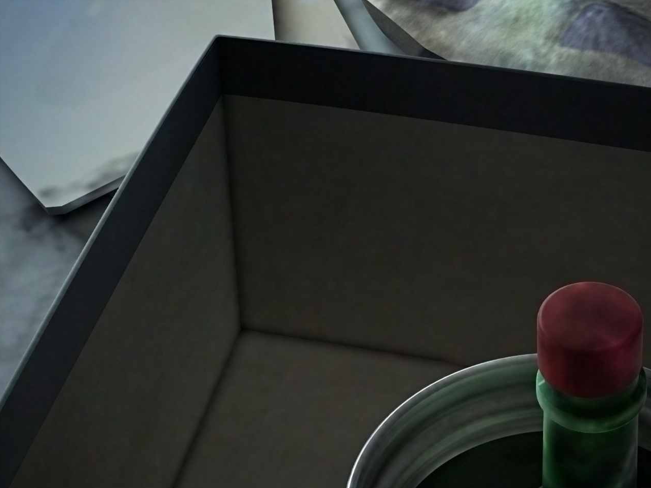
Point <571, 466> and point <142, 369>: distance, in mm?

about 193mm

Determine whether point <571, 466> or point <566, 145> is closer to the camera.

point <571, 466>

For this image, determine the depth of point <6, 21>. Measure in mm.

about 968mm

